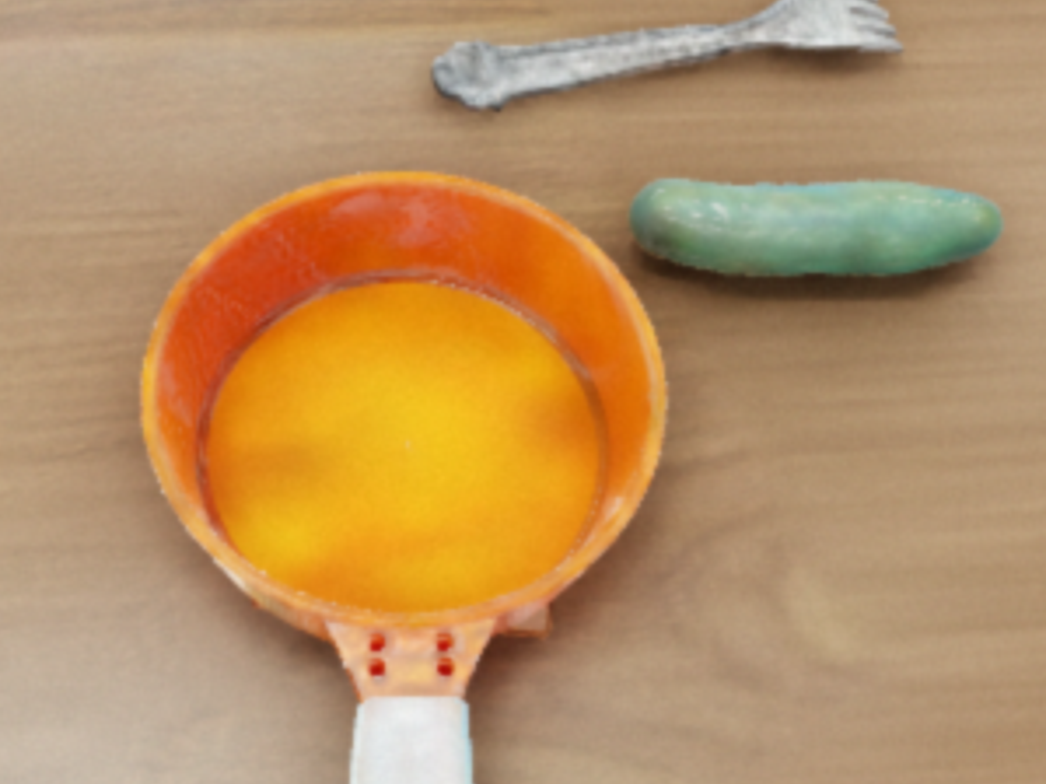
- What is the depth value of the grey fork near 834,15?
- 261 millimeters
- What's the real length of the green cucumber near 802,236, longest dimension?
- 75 millimeters
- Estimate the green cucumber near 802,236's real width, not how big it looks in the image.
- 17 millimeters
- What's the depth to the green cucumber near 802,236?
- 224 millimeters
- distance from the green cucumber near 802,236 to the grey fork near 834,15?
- 74 millimeters
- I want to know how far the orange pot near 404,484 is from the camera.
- 214 millimeters
